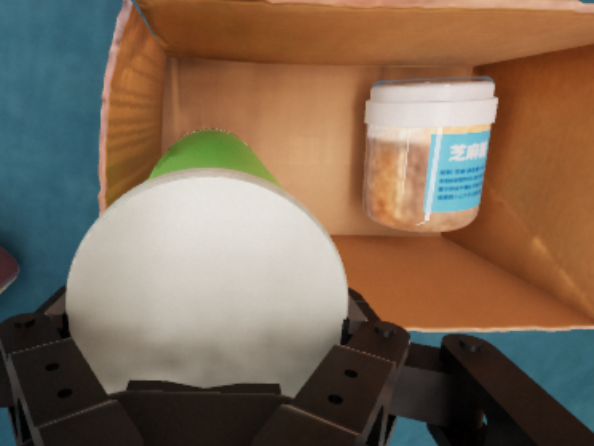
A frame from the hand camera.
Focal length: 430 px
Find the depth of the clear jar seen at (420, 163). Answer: approx. 0.271 metres
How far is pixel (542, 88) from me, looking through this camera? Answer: approx. 0.275 metres
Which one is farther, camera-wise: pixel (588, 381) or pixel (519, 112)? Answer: pixel (588, 381)
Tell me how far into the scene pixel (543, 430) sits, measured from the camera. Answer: approx. 0.084 metres
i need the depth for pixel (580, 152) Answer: approx. 0.252 metres
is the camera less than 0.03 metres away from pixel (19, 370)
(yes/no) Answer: no
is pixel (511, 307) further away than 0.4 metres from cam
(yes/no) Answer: no
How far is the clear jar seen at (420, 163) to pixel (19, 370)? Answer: approx. 0.241 metres
